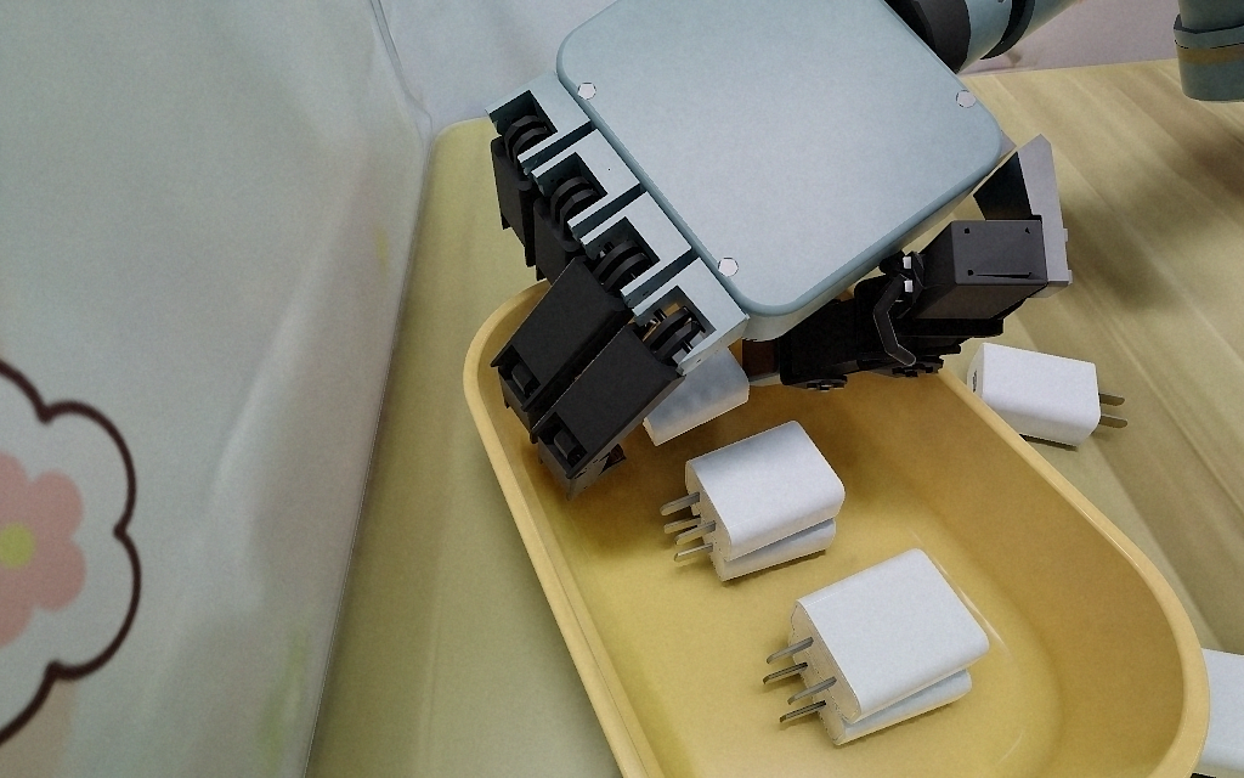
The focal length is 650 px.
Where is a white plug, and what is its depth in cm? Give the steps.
Position in the image: (738, 508)
Opposite edges: (728, 444), (770, 543)
Span in the image = sqrt((770 - 728)^2 + (543 - 444)^2) = 108 px
Physical span ≈ 3.8 cm
Depth = focal length * physical span / span in the image = 650 * 3.8 / 108 = 22.9 cm
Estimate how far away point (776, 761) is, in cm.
21.7
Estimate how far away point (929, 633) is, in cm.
19.6
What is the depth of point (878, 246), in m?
0.17
